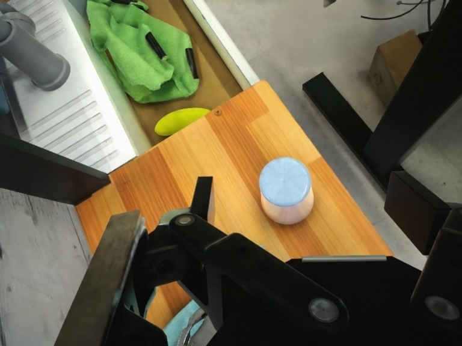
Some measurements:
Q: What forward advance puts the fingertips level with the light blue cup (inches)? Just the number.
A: 2
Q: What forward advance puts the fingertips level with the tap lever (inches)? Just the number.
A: 10
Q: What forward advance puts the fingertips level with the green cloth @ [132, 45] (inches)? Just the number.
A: 14
